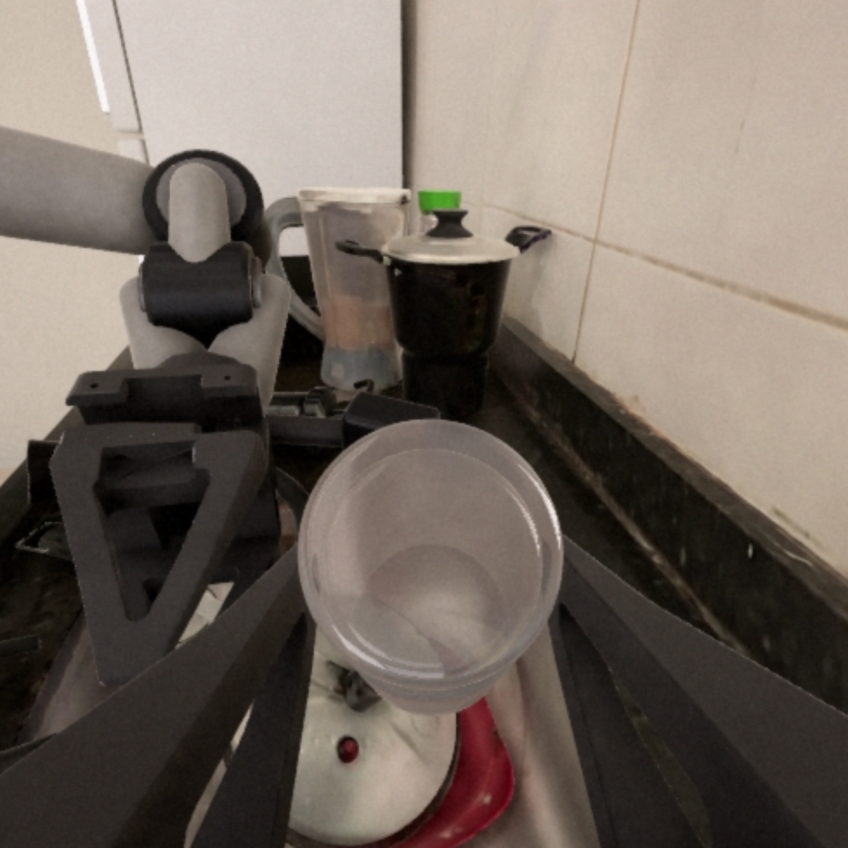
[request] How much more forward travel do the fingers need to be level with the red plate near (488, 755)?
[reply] 14.6 centimeters.
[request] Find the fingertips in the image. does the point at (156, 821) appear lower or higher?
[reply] Lower.
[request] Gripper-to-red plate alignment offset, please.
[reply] Right by 5.5 centimeters and down by 35.0 centimeters.
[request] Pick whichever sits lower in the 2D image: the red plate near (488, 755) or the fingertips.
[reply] The red plate near (488, 755).
